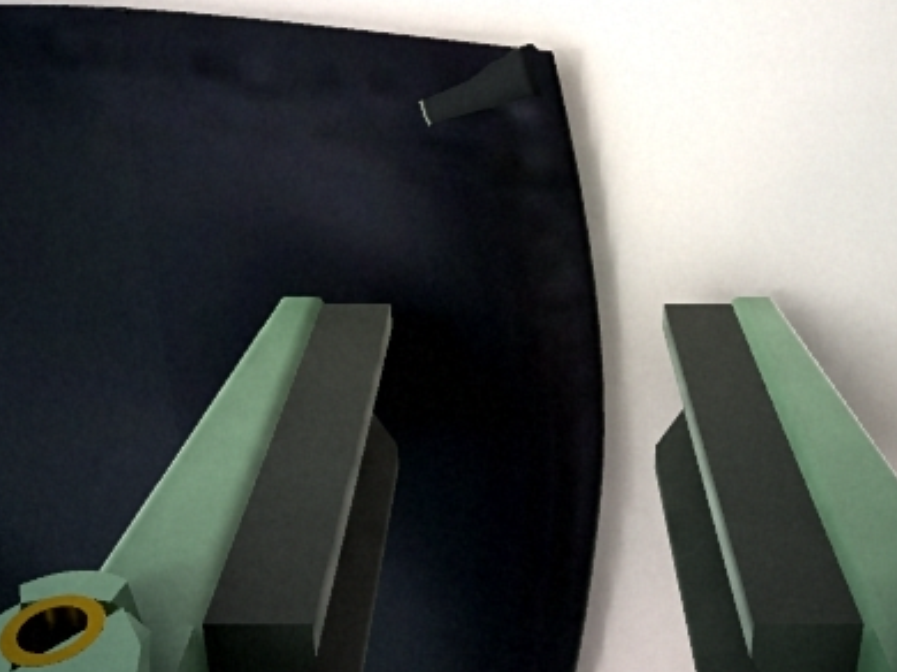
- Next target the spot at (72, 452): what gripper-frame move gets the fingertips there?
(A) right: 6.4 centimeters, down: 2.4 centimeters, forward: 2.3 centimeters (B) left: 6.4 centimeters, down: 2.4 centimeters, forward: 2.3 centimeters (C) right: 6.4 centimeters, up: 2.4 centimeters, forward: 2.3 centimeters (D) left: 6.4 centimeters, up: 2.4 centimeters, forward: 2.3 centimeters
- (B)
- lateral delta fingertips to the spot at (33, 265)
(A) left: 6.5 centimeters (B) right: 6.5 centimeters
- (A)
- If I wanted my jaws lined up with the spot at (302, 199), how far would I slide sideways?
(A) right: 2.6 centimeters (B) left: 2.6 centimeters
- (B)
- how far in front of the tool tip is the spot at (33, 265), along the approach
(A) 2.4 centimeters (B) 1.2 centimeters
- (A)
